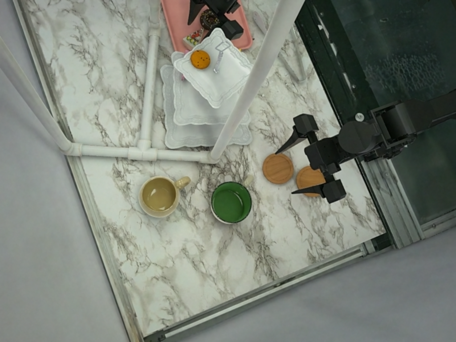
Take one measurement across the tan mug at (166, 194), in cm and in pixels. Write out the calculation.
Actual size ≈ 9.6 cm
Edge pixels: (145, 182), (178, 201)
Apparent size = √((178 − 145)² + (201 − 182)²) = 38 px
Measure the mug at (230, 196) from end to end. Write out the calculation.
Actual size ≈ 10.5 cm
Edge pixels: (229, 223), (232, 181)
Apparent size = √((232 − 229)² + (223 − 181)²) = 42 px
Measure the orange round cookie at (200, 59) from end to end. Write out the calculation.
Actual size ≈ 4.4 cm
Edge pixels: (190, 59), (210, 59)
Apparent size = 210 − 190 = 20 px
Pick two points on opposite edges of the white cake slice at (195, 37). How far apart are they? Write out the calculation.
Actual size ≈ 6.6 cm
Edge pixels: (185, 46), (203, 30)
Apparent size = √((203 − 185)² + (46 − 30)²) = 24 px
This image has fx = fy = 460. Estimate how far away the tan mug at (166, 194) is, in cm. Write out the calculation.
Distance from the camera = focal length × actual size ÷ apparent size = 460 × 9.6 ÷ 38 = 116.2 cm
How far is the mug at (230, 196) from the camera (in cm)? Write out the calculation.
Distance from the camera = focal length × actual size ÷ apparent size = 460 × 10.5 ÷ 42 = 115.0 cm
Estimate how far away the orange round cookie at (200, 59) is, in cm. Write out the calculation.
Distance from the camera = focal length × actual size ÷ apparent size = 460 × 4.4 ÷ 20 = 101.2 cm
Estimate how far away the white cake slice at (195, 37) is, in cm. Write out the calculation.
Distance from the camera = focal length × actual size ÷ apparent size = 460 × 6.6 ÷ 24 = 126.5 cm
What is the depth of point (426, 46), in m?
1.406
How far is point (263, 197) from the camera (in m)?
1.240
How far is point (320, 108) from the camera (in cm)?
131.3
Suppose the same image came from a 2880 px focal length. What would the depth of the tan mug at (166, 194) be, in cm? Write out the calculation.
Distance from the camera = focal length × actual size ÷ apparent size = 2880 × 9.6 ÷ 38 = 727.6 cm
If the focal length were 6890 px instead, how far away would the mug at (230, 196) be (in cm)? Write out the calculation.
Distance from the camera = focal length × actual size ÷ apparent size = 6890 × 10.5 ÷ 42 = 1722.5 cm
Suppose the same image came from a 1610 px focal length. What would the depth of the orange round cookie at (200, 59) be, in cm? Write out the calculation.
Distance from the camera = focal length × actual size ÷ apparent size = 1610 × 4.4 ÷ 20 = 354.2 cm
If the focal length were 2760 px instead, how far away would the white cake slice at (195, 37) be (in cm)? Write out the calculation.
Distance from the camera = focal length × actual size ÷ apparent size = 2760 × 6.6 ÷ 24 = 759.0 cm
